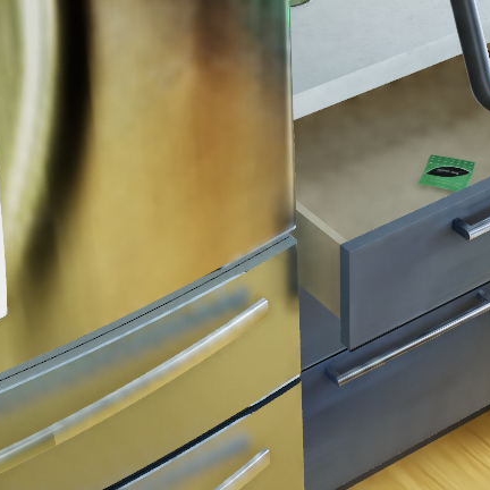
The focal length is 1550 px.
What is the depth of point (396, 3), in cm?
229.3
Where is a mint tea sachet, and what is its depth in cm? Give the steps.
Position in the image: (445, 170)
Endpoints: (425, 168), (470, 177)
Apparent size = sqrt((470 - 425)**2 + (177 - 168)**2) = 46 px
True size ~ 6.8 cm
Distance = focal length * true size / apparent size = 1550 * 6.8 / 46 = 229.1 cm
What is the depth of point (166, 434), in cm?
190.0
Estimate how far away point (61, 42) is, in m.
1.52
